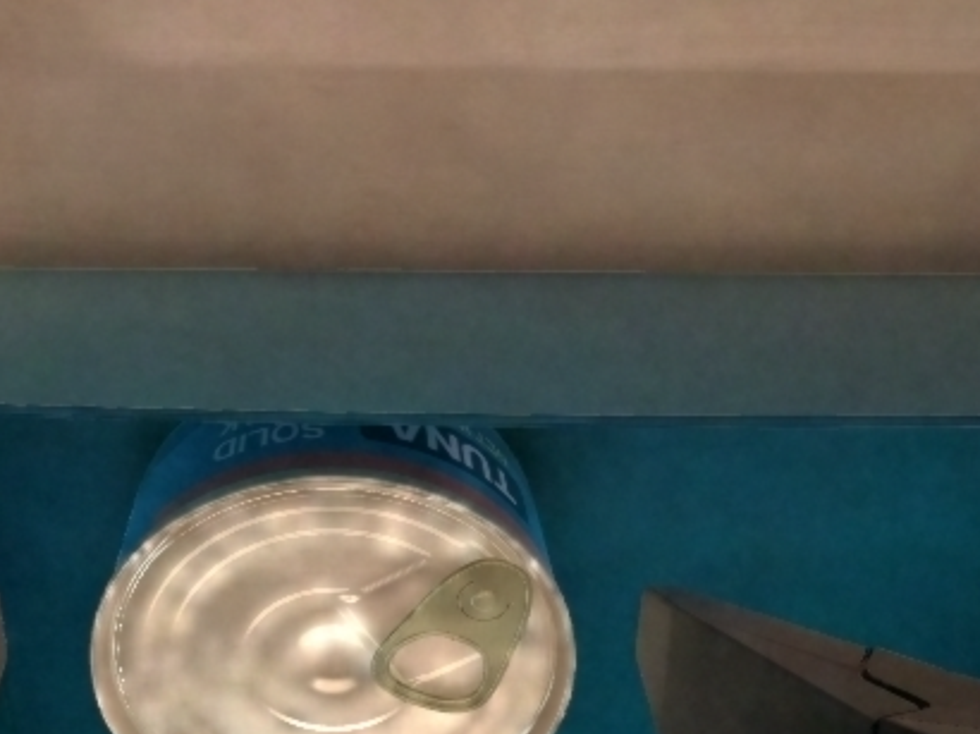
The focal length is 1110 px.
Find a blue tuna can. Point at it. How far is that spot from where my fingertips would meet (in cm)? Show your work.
Where the fingertips would meet: at (320, 608), depth ~ 13.9 cm
Blue tuna can: at (357, 632), depth ~ 19.8 cm
Ahead = object depth - fingertip depth = 19.8 - 13.9 = 5.9 cm
Right of the fingertips ~ 0.5 cm
Down from the fingertips ~ 1.0 cm
Total distance = sqrt(ahead**2 + right**2 + down**2) = sqrt(5.9**2 + 0.5**2 + 1.0**2) = 6.0 cm
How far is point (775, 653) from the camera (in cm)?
10.3
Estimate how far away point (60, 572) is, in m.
0.24
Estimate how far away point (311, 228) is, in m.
0.20
